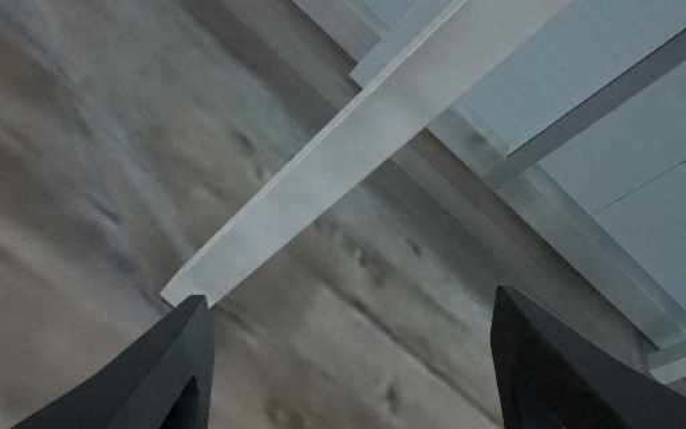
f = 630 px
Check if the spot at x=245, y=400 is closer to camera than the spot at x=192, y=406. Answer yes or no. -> no
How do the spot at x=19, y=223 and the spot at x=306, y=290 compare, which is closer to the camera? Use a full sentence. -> Measured from the camera, the closer of the spot at x=19, y=223 and the spot at x=306, y=290 is the spot at x=19, y=223.
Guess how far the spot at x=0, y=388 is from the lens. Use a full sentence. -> Looking through the camera, the spot at x=0, y=388 is about 45.5 cm away.
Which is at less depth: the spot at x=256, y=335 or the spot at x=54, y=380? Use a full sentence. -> Looking at the spot at x=256, y=335 and the spot at x=54, y=380, the camera sits closer to the spot at x=54, y=380.
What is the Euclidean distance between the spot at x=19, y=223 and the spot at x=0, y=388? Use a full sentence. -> The straight-line distance between the spot at x=19, y=223 and the spot at x=0, y=388 is 14.0 cm.
